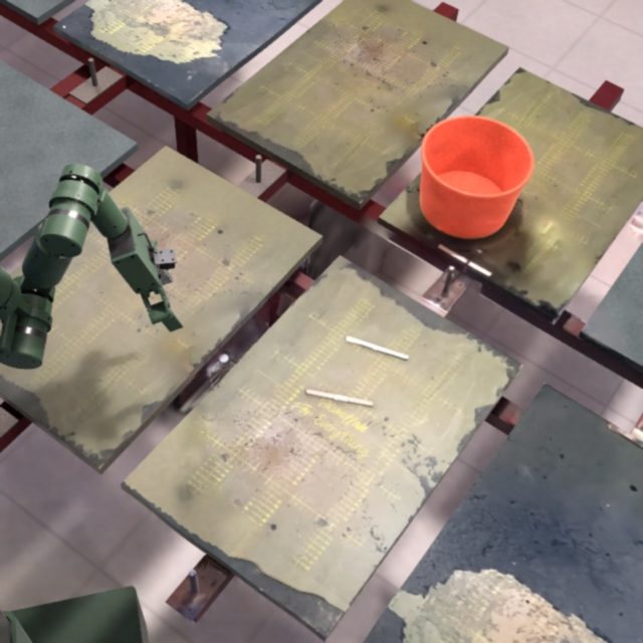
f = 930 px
Which object lies further away from the lens, the point at column 167, row 123 or the rectangular plate at column 451, row 282? Return JSON.
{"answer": "point at column 167, row 123"}
Which object lies further away from the lens, the orange bucket at column 457, row 195 or the point at column 361, row 99? Return JSON.
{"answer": "point at column 361, row 99"}
Which object lies further away from the lens, the wooden stick at column 334, row 397 or the point at column 158, row 427? Return JSON.
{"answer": "point at column 158, row 427"}
Which object lies further away from the lens, the point at column 234, row 345 or the point at column 240, row 245? Return JSON.
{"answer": "point at column 234, row 345"}
How far off is the point at column 219, row 20 from whoever took this picture? Answer in m. Return JSON.
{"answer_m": 2.25}
depth of the point at column 369, row 178
Answer in m. Return JSON.
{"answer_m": 1.98}
